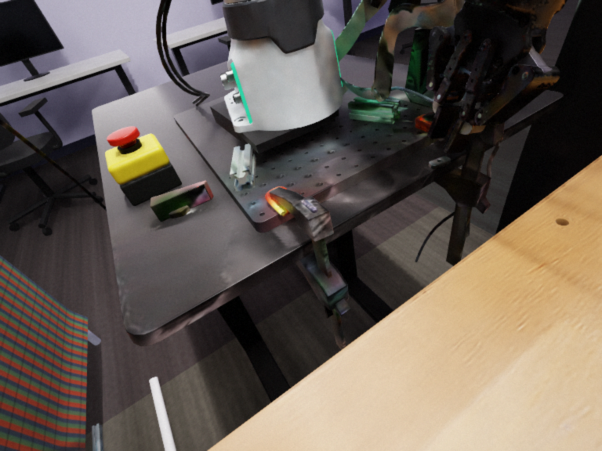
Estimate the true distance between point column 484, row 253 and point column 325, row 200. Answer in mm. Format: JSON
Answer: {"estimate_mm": 169}
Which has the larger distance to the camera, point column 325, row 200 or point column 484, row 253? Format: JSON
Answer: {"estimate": "point column 325, row 200"}
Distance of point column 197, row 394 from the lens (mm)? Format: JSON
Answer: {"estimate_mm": 1064}
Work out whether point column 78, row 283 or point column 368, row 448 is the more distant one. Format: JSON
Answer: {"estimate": "point column 78, row 283"}
